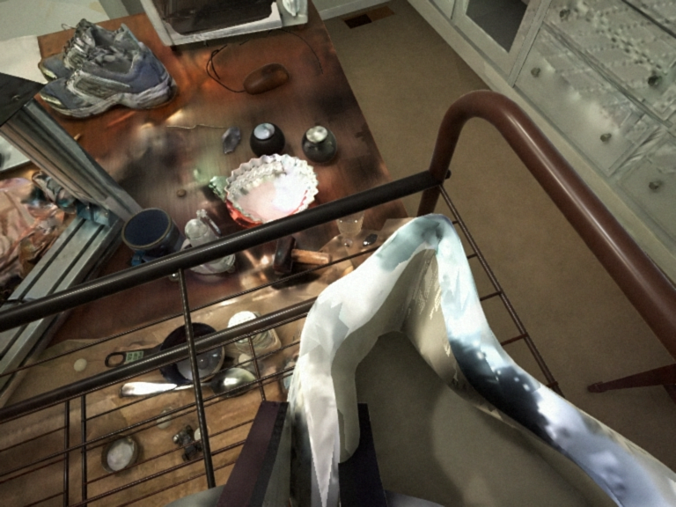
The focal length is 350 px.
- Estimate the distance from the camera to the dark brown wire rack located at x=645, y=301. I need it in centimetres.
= 12.7
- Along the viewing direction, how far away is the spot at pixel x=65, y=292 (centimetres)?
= 24.0
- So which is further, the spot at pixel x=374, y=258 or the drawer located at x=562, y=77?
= drawer located at x=562, y=77
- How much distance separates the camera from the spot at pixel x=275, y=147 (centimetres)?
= 66.5
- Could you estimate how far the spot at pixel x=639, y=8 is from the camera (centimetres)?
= 110.6
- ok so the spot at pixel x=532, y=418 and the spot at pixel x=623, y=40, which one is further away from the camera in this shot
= spot at pixel x=623, y=40
